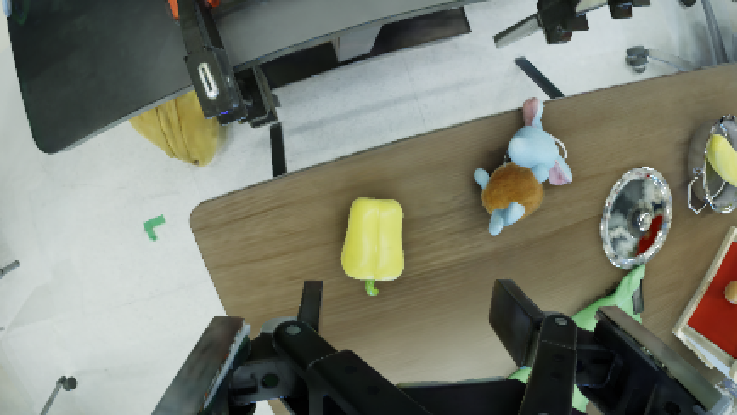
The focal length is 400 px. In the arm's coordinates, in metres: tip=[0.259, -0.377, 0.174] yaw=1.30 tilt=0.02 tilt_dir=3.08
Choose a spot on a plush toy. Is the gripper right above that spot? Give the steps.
Plush toy: at (535, 152)
Going straight down, the gripper lands at: (381, 227)
Gap right in the picture ≈ 0.109 m
Gap up in the picture ≈ 0.055 m
Picture right, in the arm's axes = (cos(yaw), sin(yaw)) = (cos(1.30), sin(1.30)) = (0.267, 0.964)
Picture up, in the arm's axes = (-sin(yaw), cos(yaw)) = (-0.964, 0.267)
Move = gap right × picture right + gap up × picture up = 0.109 × (0.267, 0.964) + 0.055 × (-0.964, 0.267) = (-0.024, 0.120) m
New position = tip + move = (0.259, -0.377) + (-0.024, 0.120) = (0.235, -0.257) m
Length of the move = √((-0.024)² + 0.120²) = 0.122 m
Lined up (within 0.02 m)? 0.122 ≥ 0.02, so no
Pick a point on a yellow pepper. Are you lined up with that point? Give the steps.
Yellow pepper: at (376, 247)
Going straight down, the gripper lands at: (381, 227)
Gap right in the picture ≈ -0.004 m
Gap up in the picture ≈ -0.013 m
Picture right, in the arm's axes = (cos(yaw), sin(yaw)) = (cos(1.30), sin(1.30)) = (0.267, 0.964)
Picture up, in the arm's axes = (-sin(yaw), cos(yaw)) = (-0.964, 0.267)
Move = gap right × picture right + gap up × picture up = -0.004 × (0.267, 0.964) + (-0.013) × (-0.964, 0.267) = (0.011, -0.007) m
New position = tip + move = (0.259, -0.377) + (0.011, -0.007) = (0.270, -0.384) m
Length of the move = √(0.011² + (-0.007)²) = 0.013 m
Lined up (within 0.02 m)? 0.013 < 0.02, so yes
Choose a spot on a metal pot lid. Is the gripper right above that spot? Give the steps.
Metal pot lid: at (627, 232)
Going straight down, the gripper lands at: (381, 227)
Gap right in the picture ≈ 0.241 m
Gap up in the picture ≈ -0.013 m
Picture right, in the arm's axes = (cos(yaw), sin(yaw)) = (cos(1.30), sin(1.30)) = (0.267, 0.964)
Picture up, in the arm's axes = (-sin(yaw), cos(yaw)) = (-0.964, 0.267)
Move = gap right × picture right + gap up × picture up = 0.241 × (0.267, 0.964) + (-0.013) × (-0.964, 0.267) = (0.077, 0.229) m
New position = tip + move = (0.259, -0.377) + (0.077, 0.229) = (0.336, -0.148) m
Length of the move = √(0.077² + 0.229²) = 0.242 m
Lined up (within 0.02 m)? 0.242 ≥ 0.02, so no
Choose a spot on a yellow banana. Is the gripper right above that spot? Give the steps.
Yellow banana: at (719, 152)
Going straight down, the gripper lands at: (381, 227)
Gap right in the picture ≈ 0.331 m
Gap up in the picture ≈ 0.073 m
Picture right, in the arm's axes = (cos(yaw), sin(yaw)) = (cos(1.30), sin(1.30)) = (0.267, 0.964)
Picture up, in the arm's axes = (-sin(yaw), cos(yaw)) = (-0.964, 0.267)
Move = gap right × picture right + gap up × picture up = 0.331 × (0.267, 0.964) + 0.073 × (-0.964, 0.267) = (0.018, 0.339) m
New position = tip + move = (0.259, -0.377) + (0.018, 0.339) = (0.277, -0.038) m
Length of the move = √(0.018² + 0.339²) = 0.339 m
Lined up (within 0.02 m)? 0.339 ≥ 0.02, so no
